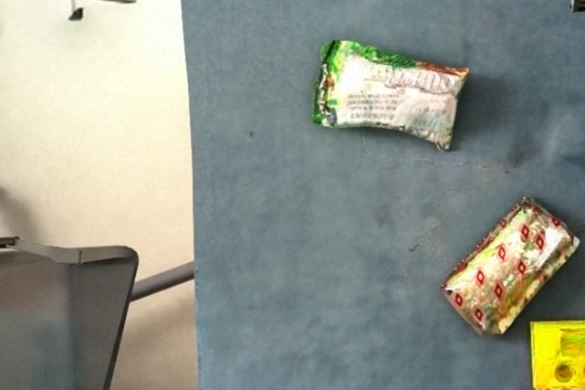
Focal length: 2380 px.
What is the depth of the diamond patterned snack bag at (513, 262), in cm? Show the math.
Real size ≈ 16.1 cm
Endpoints: (462, 317), (557, 218)
Size in pixels = √((557 - 462)² + (317 - 218)²) = 137 px
Distance from the camera = focal length · real size / size in pixels = 2380 · 16.1 / 137 = 279.7 cm
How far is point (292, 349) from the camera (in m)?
2.844
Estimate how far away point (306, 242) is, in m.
2.852
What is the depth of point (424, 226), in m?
2.840
